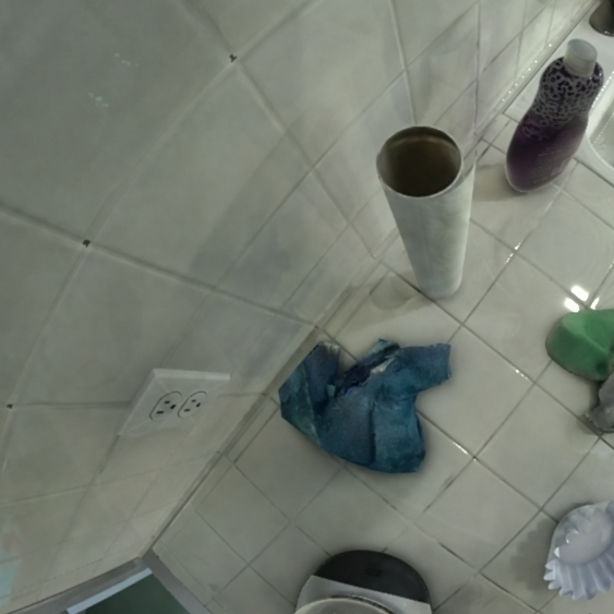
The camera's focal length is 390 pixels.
The blue towel at (390, 425) appears at a camera distance of 15.5 inches.
Pixel (332, 252) sits 14.9 inches from the camera.
The straight-line distance between pixel (272, 193) and the tall white cylinder at (430, 209) is 4.4 inches.
Pixel (587, 206) appears at a camera distance of 15.1 inches.
The distance from the camera to pixel (592, 230) is 14.9 inches.
Measured from the camera, the farther of the white paper coffee filter at (572, 552) and pixel (359, 118) is the white paper coffee filter at (572, 552).
Pixel (416, 327) lies at roughly 17.4 inches from the camera.
Of the tall white cylinder at (430, 209) and pixel (272, 193), the one farther from the camera is pixel (272, 193).
